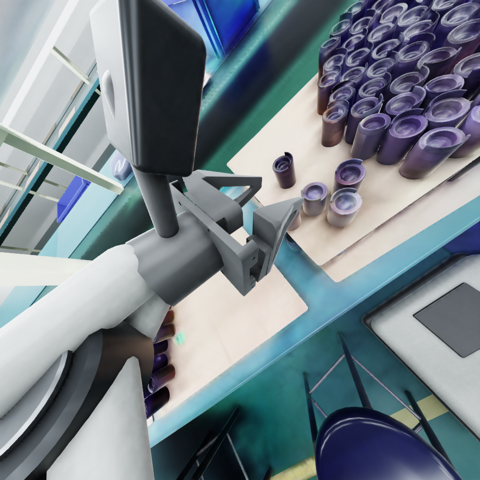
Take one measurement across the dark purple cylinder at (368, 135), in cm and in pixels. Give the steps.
Physical span ≈ 3.5 cm
Opposite edges: (356, 130), (381, 141)
Apparent span = √((381 - 356)² + (141 - 130)²) = 27 px
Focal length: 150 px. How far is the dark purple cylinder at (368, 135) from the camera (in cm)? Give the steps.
Depth = focal length × physical span / apparent span = 150 × 3.5 / 27 = 19.4 cm
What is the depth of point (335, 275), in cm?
24.0
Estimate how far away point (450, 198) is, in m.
0.204
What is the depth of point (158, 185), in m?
0.070
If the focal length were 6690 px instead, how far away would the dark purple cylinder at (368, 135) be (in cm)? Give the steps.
Depth = focal length × physical span / apparent span = 6690 × 3.5 / 27 = 867.2 cm
